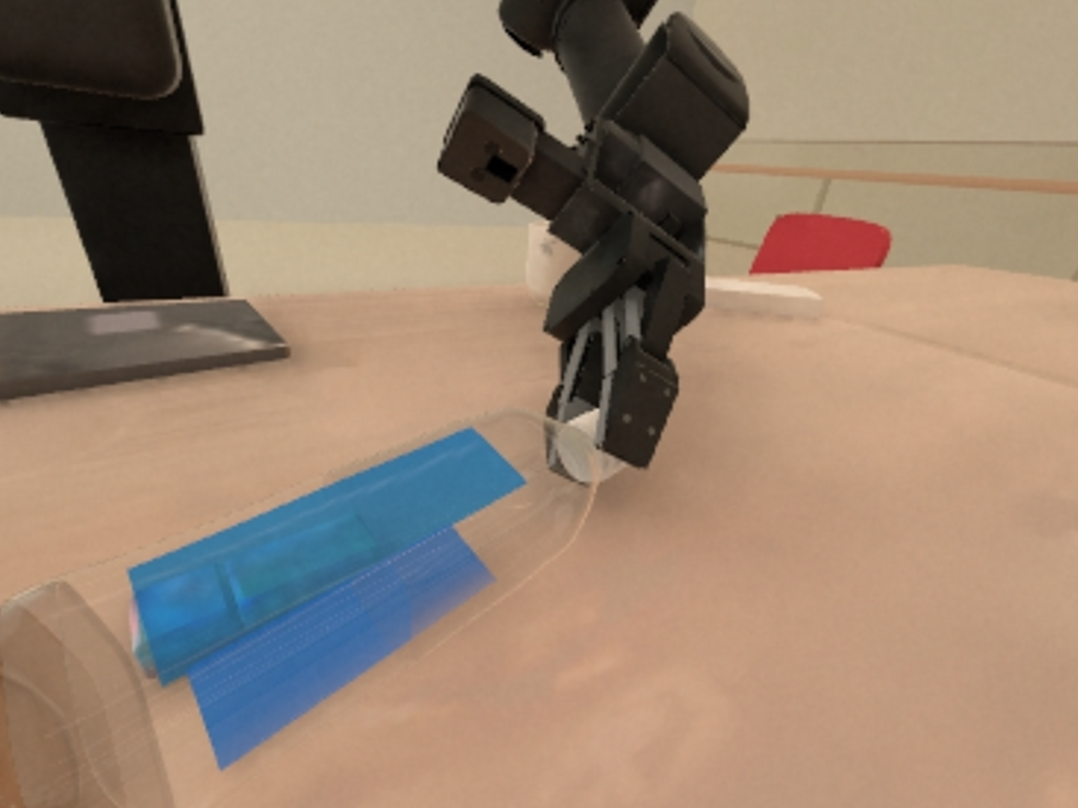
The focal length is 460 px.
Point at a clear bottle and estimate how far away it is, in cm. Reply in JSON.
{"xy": [127, 721], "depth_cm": 9.1}
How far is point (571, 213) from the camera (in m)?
0.275
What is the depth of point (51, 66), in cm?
42.3
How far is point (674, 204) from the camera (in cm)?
31.4
